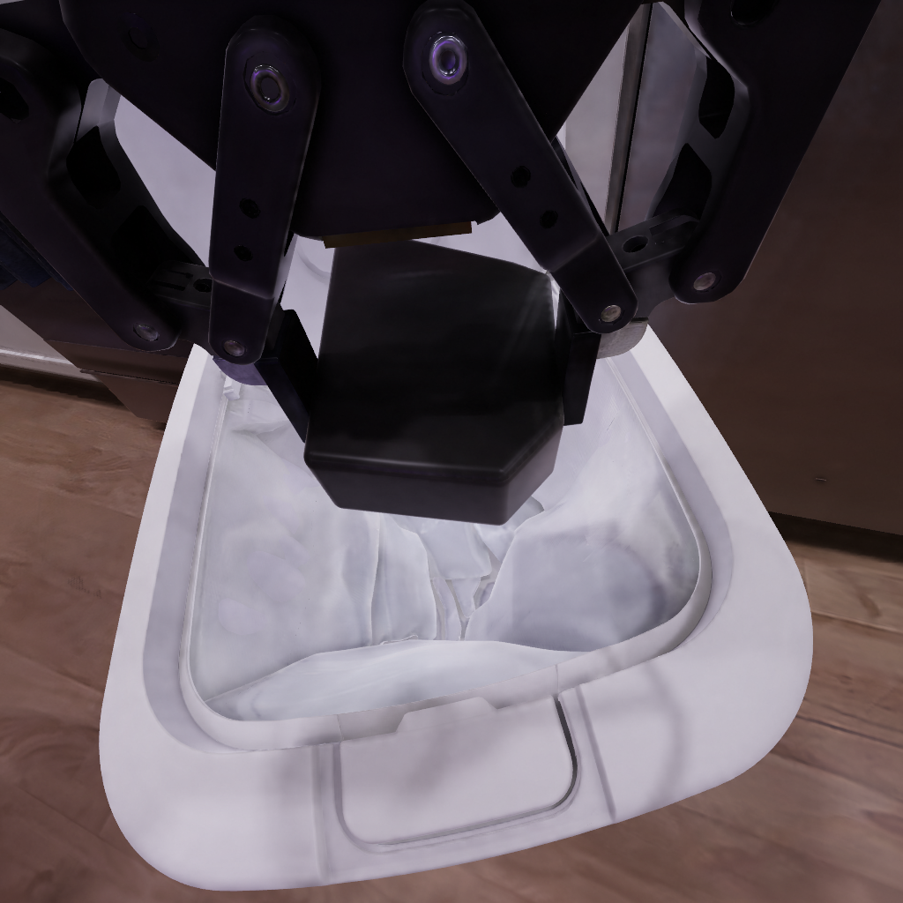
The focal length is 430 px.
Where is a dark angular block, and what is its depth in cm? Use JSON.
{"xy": [409, 369], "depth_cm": 13.1}
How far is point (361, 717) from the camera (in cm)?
17.7
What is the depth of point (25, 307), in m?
0.78
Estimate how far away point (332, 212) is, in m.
0.08
